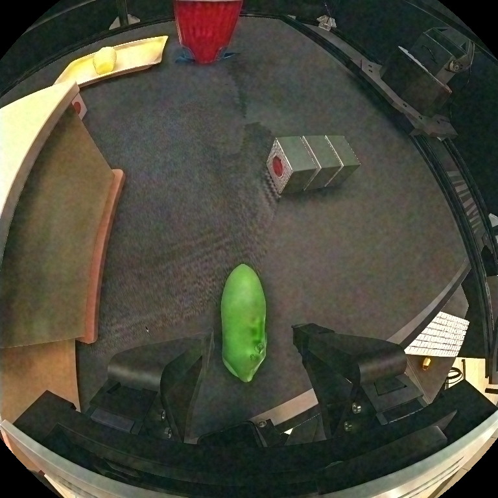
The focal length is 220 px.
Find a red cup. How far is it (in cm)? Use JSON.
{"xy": [200, 45], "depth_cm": 19.2}
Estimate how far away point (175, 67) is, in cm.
22.0
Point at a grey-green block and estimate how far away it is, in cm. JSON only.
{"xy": [347, 163], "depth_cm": 16.1}
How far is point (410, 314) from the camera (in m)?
0.176
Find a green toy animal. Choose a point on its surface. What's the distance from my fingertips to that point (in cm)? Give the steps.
Where the fingertips would meet: at (252, 333), depth ≈ 13.3 cm
Green toy animal: at (249, 317), depth ≈ 12.7 cm
Forward = object depth − fingertip depth = 12.7 − 13.3 = -0.6 cm
Right of the fingertips ≈ -0.2 cm
Down from the fingertips ≈ -1.3 cm
Distance = √(forward² + right² + down²) = √((-0.6)² + (-0.2)² + (-1.3)²) = 1.4 cm
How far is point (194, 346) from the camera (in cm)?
9.2
